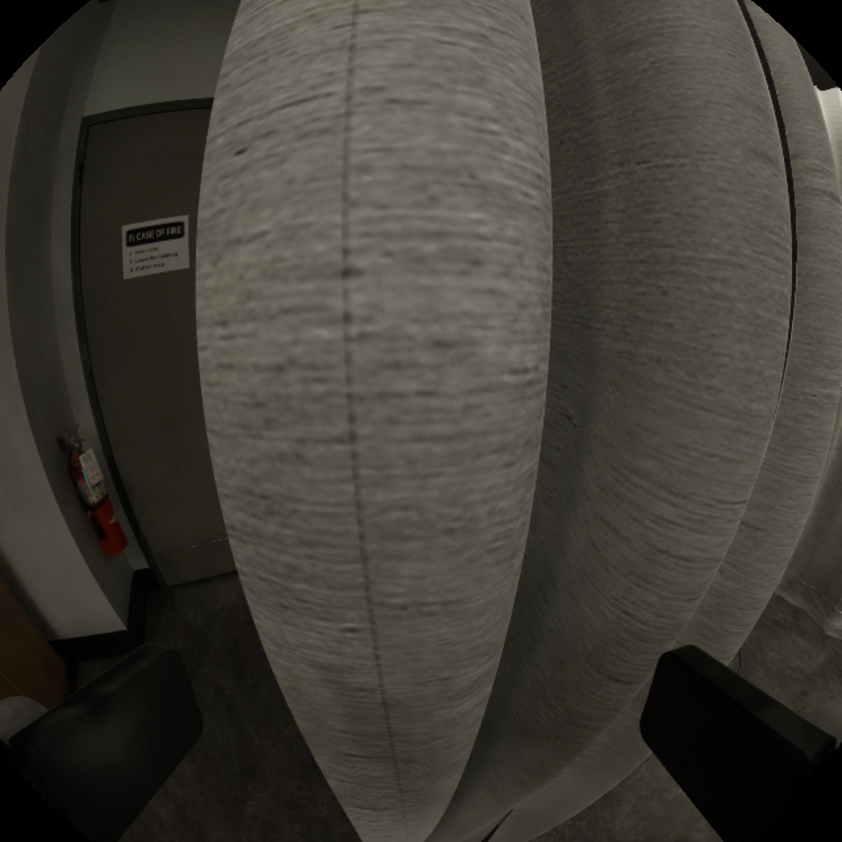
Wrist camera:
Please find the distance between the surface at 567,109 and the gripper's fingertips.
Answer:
21.4 cm
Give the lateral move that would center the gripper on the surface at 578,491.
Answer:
7.0 cm right
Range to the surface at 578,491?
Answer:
15.1 cm
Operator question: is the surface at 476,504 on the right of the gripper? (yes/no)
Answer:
Yes
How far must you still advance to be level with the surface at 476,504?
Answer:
1.1 cm
